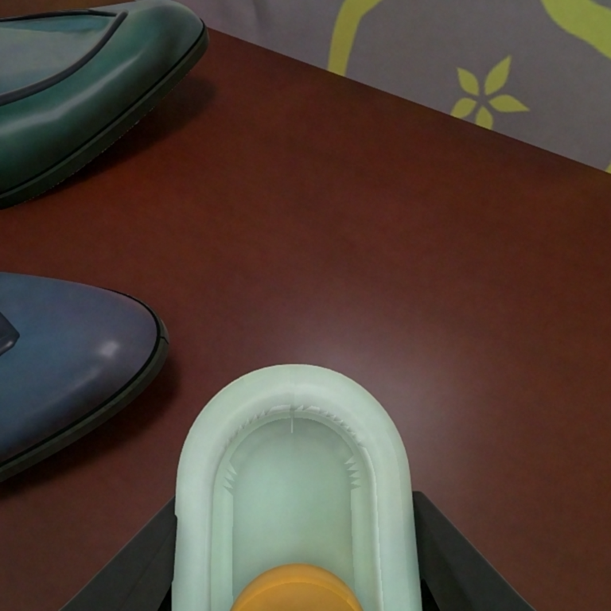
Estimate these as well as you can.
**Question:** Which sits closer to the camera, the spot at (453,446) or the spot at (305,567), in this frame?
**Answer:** the spot at (305,567)

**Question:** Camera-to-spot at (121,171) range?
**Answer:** 24.5cm

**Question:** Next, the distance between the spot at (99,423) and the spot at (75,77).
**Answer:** 17.2cm

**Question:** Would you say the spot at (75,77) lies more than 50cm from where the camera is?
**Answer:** no

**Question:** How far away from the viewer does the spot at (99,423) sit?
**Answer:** 14.7cm

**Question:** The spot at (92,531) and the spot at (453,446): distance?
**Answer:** 13.6cm

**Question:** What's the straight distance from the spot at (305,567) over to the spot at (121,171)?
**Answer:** 23.0cm

